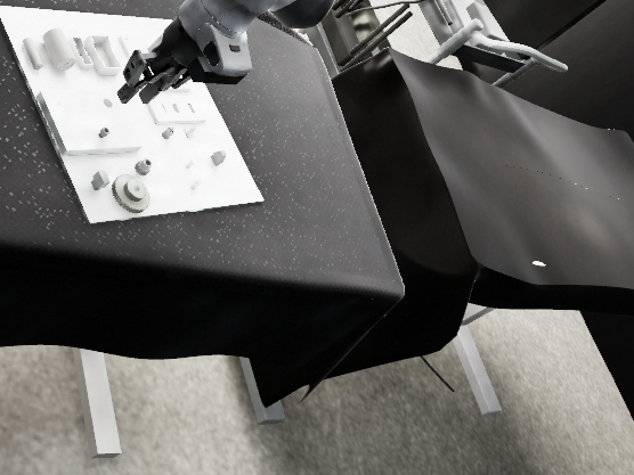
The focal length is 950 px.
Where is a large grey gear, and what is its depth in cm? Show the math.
Position in the image: (135, 193)
Opposite edges: (116, 179), (145, 208)
Apparent size = √((145 - 116)² + (208 - 179)²) = 41 px
Physical size ≈ 6.1 cm
Distance = focal length · physical size / apparent size = 950 · 6.1 / 41 = 141.3 cm
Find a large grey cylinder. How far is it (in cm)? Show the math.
Position in the image: (65, 56)
Opposite edges: (49, 29), (69, 69)
Apparent size = √((69 - 49)² + (69 - 29)²) = 45 px
Physical size ≈ 6.7 cm
Distance = focal length · physical size / apparent size = 950 · 6.7 / 45 = 141.4 cm
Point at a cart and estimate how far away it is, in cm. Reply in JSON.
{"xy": [514, 70], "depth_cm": 264.9}
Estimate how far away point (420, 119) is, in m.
2.157
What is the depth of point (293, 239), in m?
1.623
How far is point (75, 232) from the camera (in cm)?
131.5
